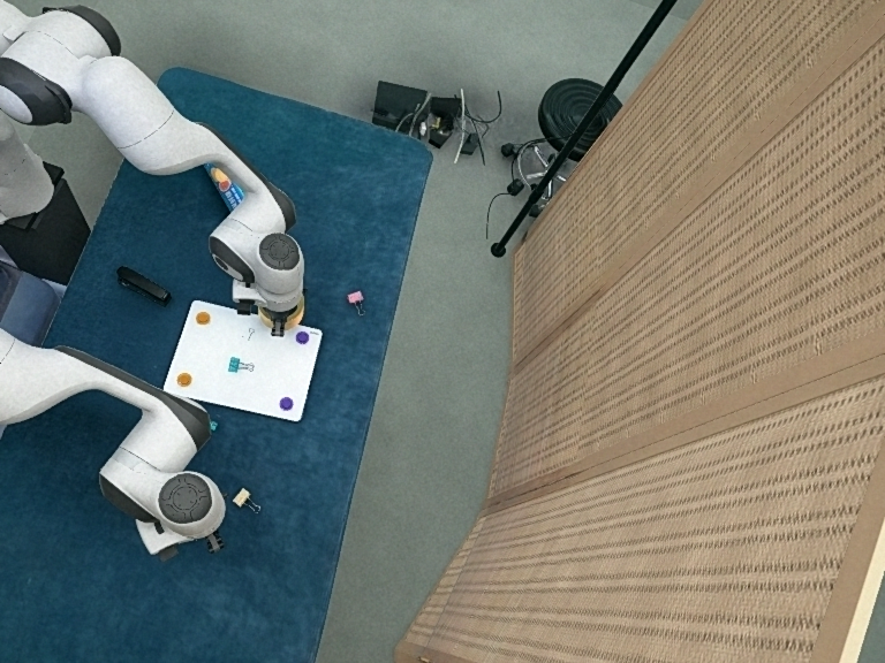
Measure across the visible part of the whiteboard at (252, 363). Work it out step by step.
Real span ≈ 30.1 cm
Edges: (176, 345), (312, 378)
Span in pixels = sqrt((312 - 176)^2 + (378 - 345)^2) = 140 px
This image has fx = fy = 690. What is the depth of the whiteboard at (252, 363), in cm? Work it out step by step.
Distance = focal length * real span / span in pixels = 690 * 30.1 / 140 = 148.3 cm
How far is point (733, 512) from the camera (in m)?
0.88
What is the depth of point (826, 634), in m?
0.60
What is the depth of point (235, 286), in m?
1.31
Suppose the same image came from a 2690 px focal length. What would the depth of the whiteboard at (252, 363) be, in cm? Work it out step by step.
Distance = focal length * real span / span in pixels = 2690 * 30.1 / 140 = 578.4 cm
